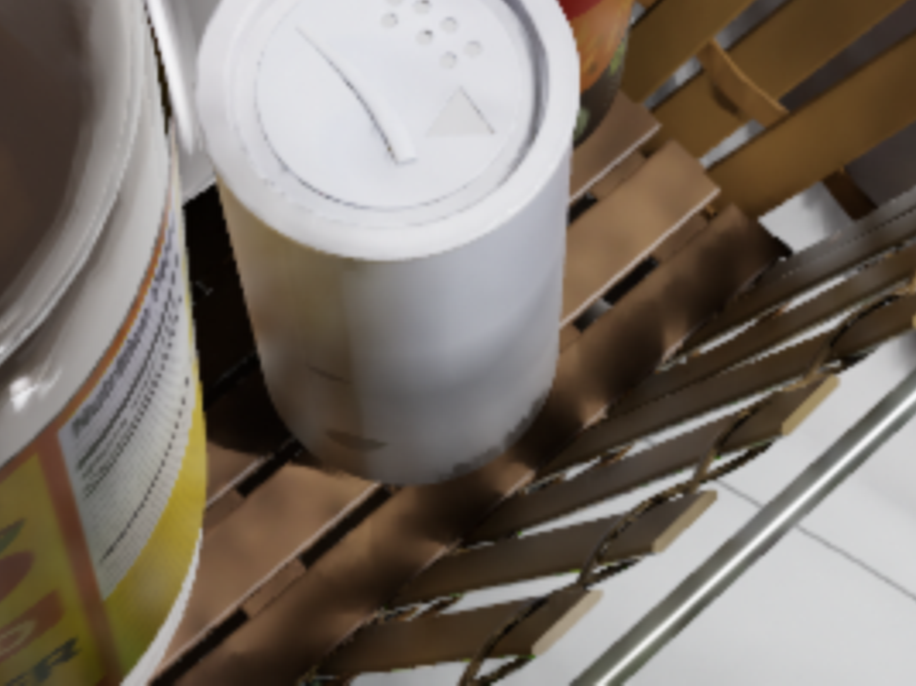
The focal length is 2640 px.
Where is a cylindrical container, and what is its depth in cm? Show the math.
Pixel: (382, 409)
Edge pixels: (254, 337), (562, 304)
Apparent size = sqrt((562 - 254)**2 + (337 - 304)**2) = 310 px
True size ~ 3.9 cm
Depth = focal length * true size / apparent size = 2640 * 3.9 / 310 = 33.2 cm
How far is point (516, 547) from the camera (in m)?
0.33
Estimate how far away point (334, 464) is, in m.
0.36
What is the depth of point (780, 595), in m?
0.37
